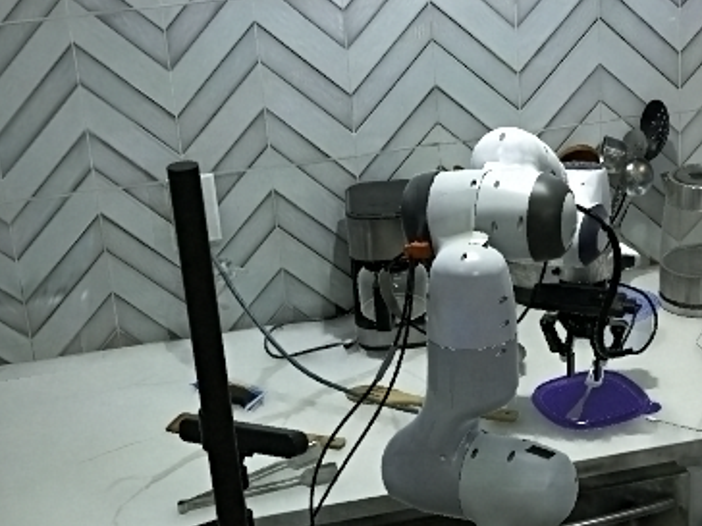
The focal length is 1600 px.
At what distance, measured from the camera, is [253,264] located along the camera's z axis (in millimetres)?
2823

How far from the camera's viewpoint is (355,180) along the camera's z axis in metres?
2.800

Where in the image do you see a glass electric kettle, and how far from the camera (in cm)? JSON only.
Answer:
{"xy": [701, 199], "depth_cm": 268.3}

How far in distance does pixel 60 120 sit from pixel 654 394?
1.067 m

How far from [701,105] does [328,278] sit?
0.741 meters

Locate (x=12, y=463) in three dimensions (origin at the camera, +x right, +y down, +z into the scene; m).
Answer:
(-0.521, 0.309, 2.488)

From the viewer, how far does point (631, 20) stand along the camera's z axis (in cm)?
278.4

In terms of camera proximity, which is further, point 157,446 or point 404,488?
point 157,446

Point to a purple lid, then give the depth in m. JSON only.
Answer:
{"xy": [608, 411], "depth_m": 2.471}

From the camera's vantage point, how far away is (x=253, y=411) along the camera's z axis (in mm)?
2577

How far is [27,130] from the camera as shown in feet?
8.740

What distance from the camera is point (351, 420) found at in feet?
8.263

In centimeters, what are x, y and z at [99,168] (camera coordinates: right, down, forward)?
(-42.1, -15.8, 270.9)

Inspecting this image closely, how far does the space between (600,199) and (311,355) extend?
2.132ft

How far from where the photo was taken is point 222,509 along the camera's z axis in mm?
1712

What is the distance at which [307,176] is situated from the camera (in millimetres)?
2780

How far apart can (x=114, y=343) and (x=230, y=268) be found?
0.298m

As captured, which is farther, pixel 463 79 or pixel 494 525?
pixel 463 79
